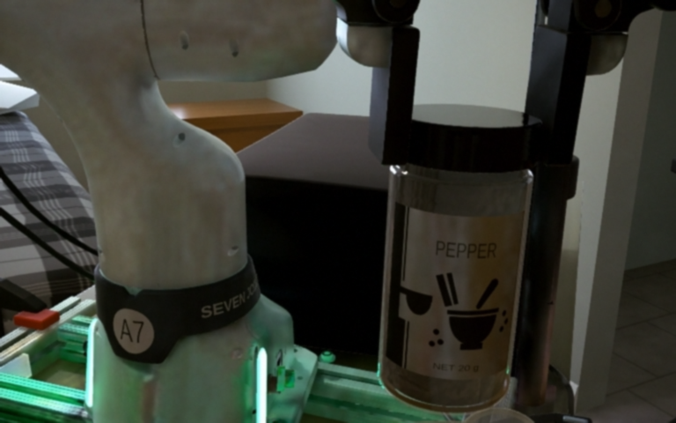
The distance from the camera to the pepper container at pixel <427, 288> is 0.214 meters.
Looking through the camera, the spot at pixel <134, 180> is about 0.487 meters away.
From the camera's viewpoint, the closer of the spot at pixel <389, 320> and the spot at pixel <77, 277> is the spot at pixel <389, 320>.
